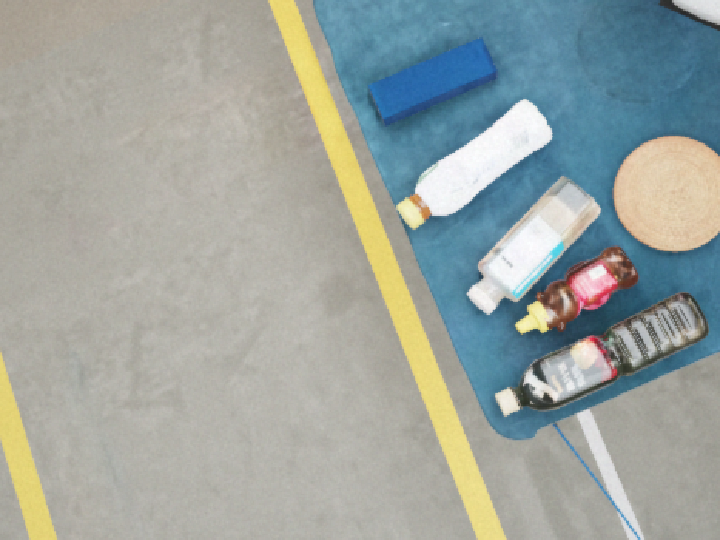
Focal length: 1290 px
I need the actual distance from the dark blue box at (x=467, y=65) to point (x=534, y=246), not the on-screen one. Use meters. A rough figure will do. 0.3m
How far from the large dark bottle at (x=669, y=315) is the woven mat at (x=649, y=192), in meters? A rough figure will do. 0.2m
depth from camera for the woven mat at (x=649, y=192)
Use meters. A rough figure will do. 1.7m
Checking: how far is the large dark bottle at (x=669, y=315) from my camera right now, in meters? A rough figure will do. 1.6m
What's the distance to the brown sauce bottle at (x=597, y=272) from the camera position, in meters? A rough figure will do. 1.6m
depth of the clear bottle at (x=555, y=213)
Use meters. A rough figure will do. 1.6m
